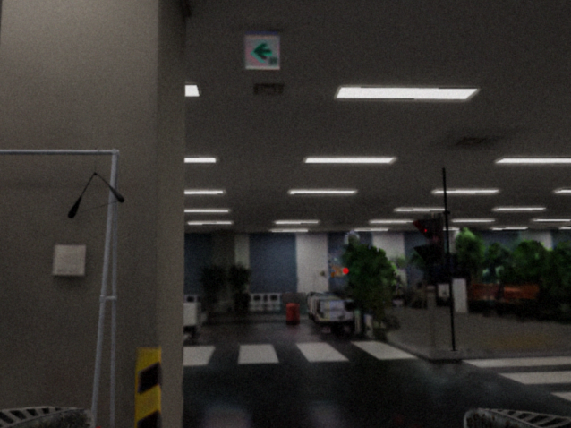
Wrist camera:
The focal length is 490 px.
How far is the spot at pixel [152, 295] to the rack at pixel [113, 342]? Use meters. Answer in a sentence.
The actual distance between the spot at pixel [152, 295] and the rack at pixel [113, 342] is close to 0.24 metres.

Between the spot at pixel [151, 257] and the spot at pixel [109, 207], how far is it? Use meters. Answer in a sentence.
The straight-line distance between the spot at pixel [109, 207] and the spot at pixel [151, 257] is 0.33 metres.

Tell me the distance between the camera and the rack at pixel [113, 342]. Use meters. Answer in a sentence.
In camera coordinates, the rack at pixel [113, 342] has a depth of 1.87 metres.

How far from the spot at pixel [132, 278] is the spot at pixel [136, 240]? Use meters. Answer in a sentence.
The spot at pixel [132, 278] lies at a distance from the spot at pixel [136, 240] of about 0.16 metres.

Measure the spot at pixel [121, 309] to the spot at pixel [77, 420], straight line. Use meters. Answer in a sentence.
distance from the spot at pixel [121, 309] to the spot at pixel [77, 420] is roughly 2.02 metres

